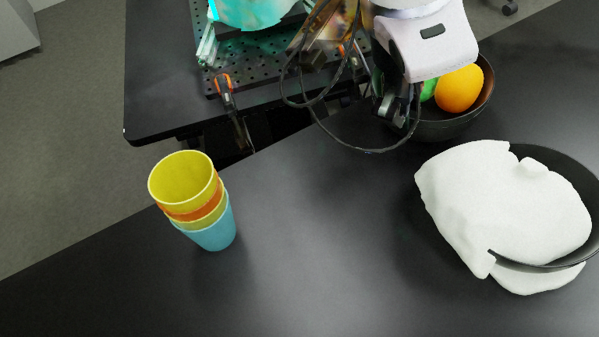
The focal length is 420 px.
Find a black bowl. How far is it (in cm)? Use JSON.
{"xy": [422, 133], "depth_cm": 59.1}
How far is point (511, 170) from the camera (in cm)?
50.4
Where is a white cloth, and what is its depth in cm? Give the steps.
Position in the image: (505, 205)
Opposite edges: (455, 146), (566, 283)
Span in the image = sqrt((566 - 455)^2 + (283 - 146)^2) = 176 px
Actual span ≈ 19.9 cm
Distance from the camera = focal length * actual span / span in the image = 420 * 19.9 / 176 = 47.5 cm
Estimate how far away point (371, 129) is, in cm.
67.6
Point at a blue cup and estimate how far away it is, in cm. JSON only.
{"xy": [221, 238], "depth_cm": 55.7}
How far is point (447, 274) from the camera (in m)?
0.522
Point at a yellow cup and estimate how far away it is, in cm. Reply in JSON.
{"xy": [175, 175], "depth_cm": 52.9}
